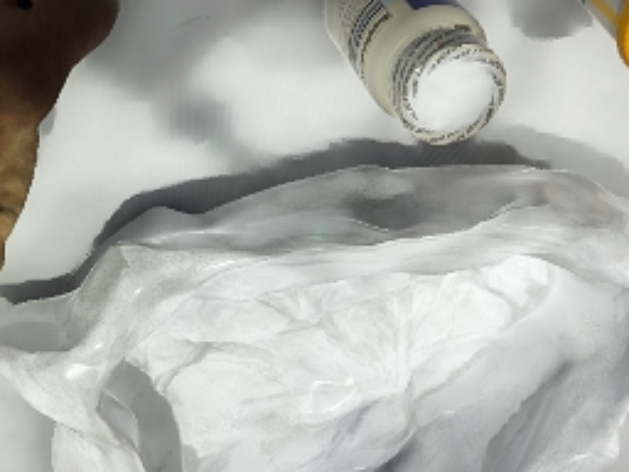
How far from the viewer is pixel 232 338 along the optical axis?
0.50m

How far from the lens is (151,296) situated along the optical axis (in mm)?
403

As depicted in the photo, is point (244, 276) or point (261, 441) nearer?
point (244, 276)

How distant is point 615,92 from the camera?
490mm

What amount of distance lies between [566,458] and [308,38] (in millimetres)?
254

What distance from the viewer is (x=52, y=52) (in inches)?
13.56

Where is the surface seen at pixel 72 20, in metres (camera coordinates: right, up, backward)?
(-0.085, 0.075, -0.352)

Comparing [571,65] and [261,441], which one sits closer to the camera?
[571,65]

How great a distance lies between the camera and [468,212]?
1.382ft

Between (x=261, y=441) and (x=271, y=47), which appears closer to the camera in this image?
(x=271, y=47)

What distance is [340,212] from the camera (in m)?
0.42

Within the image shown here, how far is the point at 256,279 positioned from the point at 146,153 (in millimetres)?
72

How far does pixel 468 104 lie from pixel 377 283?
6.09 inches

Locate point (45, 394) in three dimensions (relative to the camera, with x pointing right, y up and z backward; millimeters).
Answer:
(-110, -65, -408)

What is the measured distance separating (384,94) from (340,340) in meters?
0.19

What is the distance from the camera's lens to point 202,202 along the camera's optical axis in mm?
457

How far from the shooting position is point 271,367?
0.52 m
